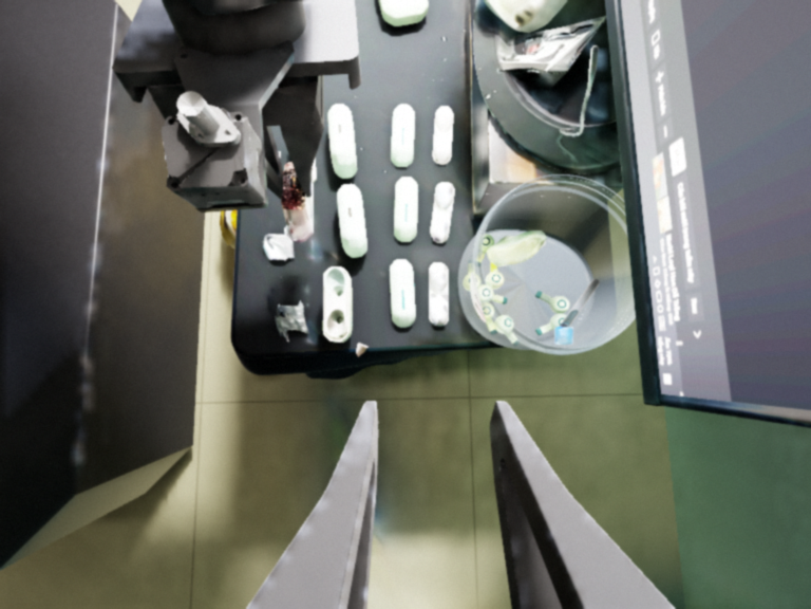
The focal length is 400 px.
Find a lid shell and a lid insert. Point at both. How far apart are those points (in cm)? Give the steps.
Lid shell: at (404, 126), depth ≈ 35.6 cm
Lid insert: at (436, 290), depth ≈ 34.9 cm
Offset in the image plane ≈ 14.9 cm
Depth offset = 35.6 - 34.9 = 0.7 cm
Straight-line distance = sqrt(offset in the image plane^2 + depth offset^2) = sqrt(14.9^2 + 0.7^2) = 14.9 cm
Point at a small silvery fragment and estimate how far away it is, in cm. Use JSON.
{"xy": [285, 250], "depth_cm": 34.7}
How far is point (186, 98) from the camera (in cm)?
11.3
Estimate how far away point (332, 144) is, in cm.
33.8
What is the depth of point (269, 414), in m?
0.592
